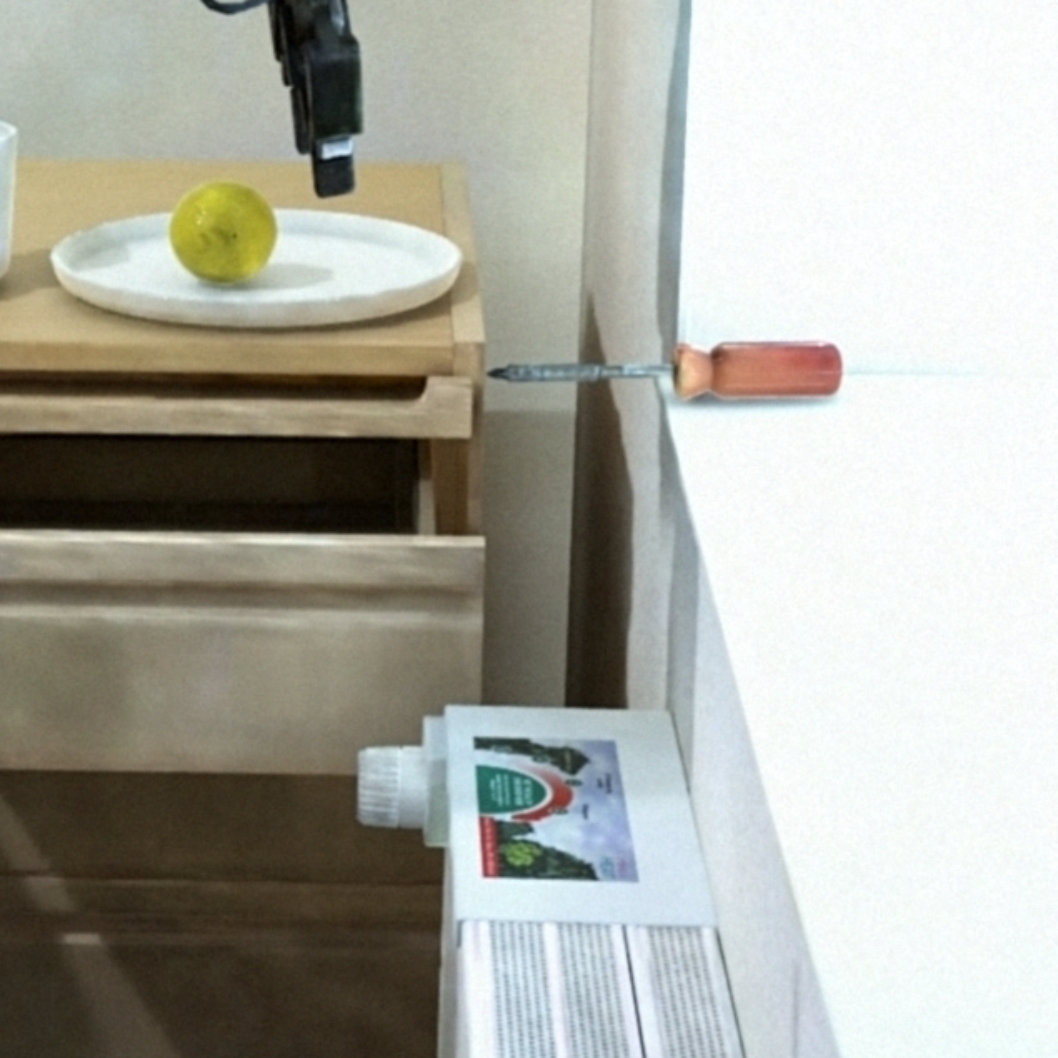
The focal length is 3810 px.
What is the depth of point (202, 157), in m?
3.029
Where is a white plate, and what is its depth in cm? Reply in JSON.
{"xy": [394, 275], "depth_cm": 245.9}
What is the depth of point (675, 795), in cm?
193.4
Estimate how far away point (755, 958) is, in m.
1.615
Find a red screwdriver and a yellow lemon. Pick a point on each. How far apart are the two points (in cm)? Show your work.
Red screwdriver: pixel (742, 372), depth ~ 201.4 cm
Yellow lemon: pixel (235, 220), depth ~ 239.6 cm
Gap across the image ~ 28.8 cm
Depth gap = 239.6 - 201.4 = 38.2 cm
Total distance = sqrt(gap across the image**2 + depth gap**2) = sqrt(28.8**2 + 38.2**2) = 47.8 cm
